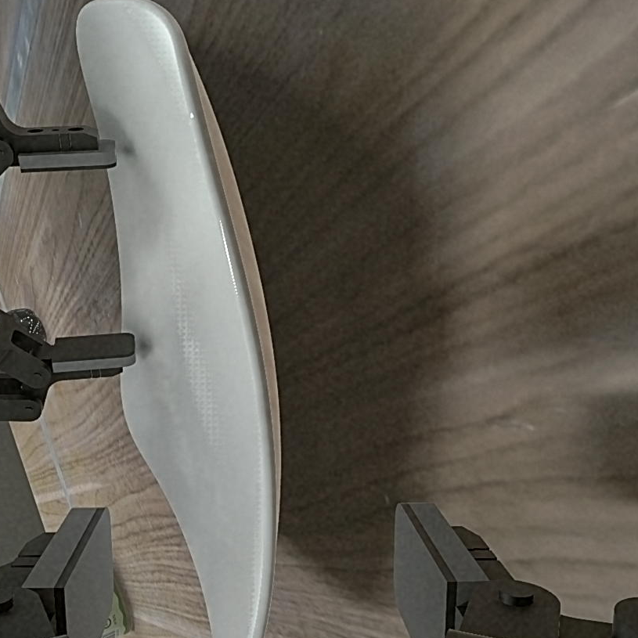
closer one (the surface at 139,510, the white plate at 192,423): white plate at 192,423
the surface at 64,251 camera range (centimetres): 46.9
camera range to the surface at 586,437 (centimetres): 16.4
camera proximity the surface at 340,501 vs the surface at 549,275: surface at 549,275
